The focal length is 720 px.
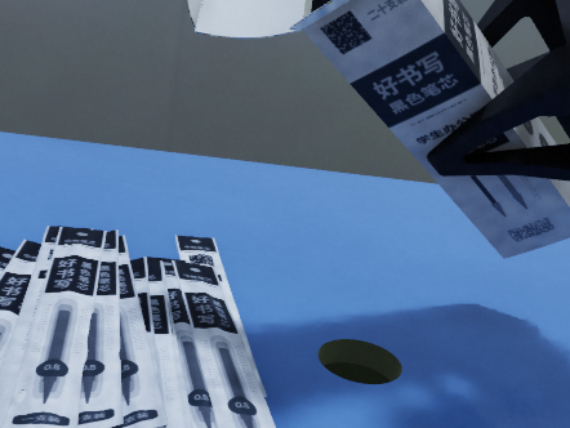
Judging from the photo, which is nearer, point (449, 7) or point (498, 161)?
point (449, 7)

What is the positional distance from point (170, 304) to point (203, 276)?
43mm

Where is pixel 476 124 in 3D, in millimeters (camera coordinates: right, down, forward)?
(81, -38, 309)

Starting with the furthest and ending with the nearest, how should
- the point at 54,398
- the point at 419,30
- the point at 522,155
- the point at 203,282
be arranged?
the point at 203,282, the point at 522,155, the point at 419,30, the point at 54,398

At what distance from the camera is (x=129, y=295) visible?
0.341 meters

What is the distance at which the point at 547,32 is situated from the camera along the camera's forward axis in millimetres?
335

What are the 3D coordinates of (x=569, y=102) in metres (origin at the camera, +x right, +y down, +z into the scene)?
(0.107, -0.042, 0.277)

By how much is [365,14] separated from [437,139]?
0.244 ft

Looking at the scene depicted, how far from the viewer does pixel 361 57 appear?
29.6cm

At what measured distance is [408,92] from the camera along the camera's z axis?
30.8cm

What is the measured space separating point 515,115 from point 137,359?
181 mm

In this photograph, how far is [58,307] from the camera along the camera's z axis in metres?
0.317

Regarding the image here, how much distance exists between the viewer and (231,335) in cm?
34.2

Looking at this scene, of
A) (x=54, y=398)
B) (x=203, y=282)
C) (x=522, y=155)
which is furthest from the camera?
(x=203, y=282)

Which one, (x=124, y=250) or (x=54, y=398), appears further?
(x=124, y=250)

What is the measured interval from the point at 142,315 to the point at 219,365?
0.154 ft

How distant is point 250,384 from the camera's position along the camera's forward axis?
0.307 metres

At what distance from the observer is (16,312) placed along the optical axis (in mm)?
315

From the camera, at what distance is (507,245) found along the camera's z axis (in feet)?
1.253

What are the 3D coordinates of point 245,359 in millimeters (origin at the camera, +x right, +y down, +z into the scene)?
(-18, 66, 327)

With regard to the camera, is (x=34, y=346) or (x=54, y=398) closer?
(x=54, y=398)

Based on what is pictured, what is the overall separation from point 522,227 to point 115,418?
8.86 inches

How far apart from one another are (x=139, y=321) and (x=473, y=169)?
166mm
